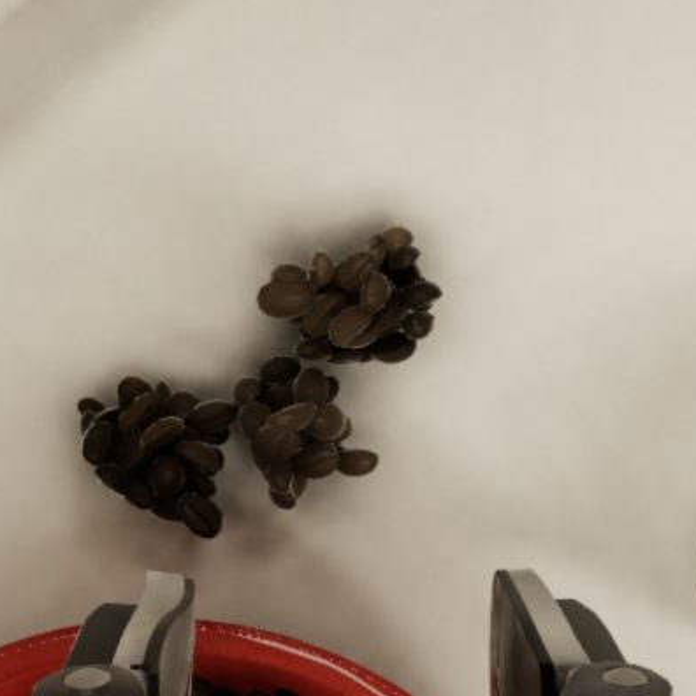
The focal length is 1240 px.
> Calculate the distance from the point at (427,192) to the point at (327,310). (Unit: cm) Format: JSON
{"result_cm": 3.6}
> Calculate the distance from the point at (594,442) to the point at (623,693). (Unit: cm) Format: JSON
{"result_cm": 15.2}
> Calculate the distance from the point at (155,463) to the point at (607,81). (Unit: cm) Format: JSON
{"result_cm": 12.7}
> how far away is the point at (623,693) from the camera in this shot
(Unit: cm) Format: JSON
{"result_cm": 13.8}
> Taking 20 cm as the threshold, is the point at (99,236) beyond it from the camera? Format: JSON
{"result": true}
